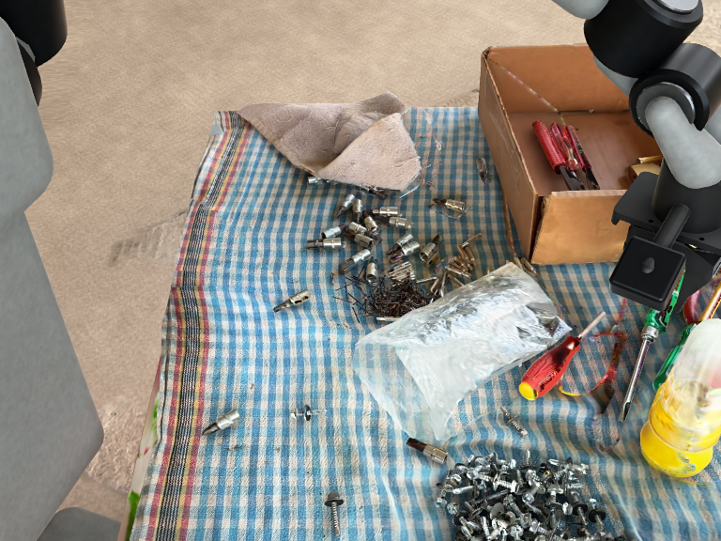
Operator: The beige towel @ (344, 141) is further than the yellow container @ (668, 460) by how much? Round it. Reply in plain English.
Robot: I'd say 29cm.
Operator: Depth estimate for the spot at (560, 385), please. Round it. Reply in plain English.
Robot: That's 71cm.
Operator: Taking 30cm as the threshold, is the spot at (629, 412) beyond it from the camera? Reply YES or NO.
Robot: YES
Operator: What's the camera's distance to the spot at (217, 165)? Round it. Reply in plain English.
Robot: Roughly 94cm.
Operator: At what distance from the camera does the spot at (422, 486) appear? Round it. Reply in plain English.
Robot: Maybe 64cm.
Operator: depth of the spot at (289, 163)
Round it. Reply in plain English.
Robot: Roughly 94cm from the viewpoint.
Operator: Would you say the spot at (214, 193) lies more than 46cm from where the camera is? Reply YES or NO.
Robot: YES
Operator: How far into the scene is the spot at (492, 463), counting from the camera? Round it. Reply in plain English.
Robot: About 64cm.
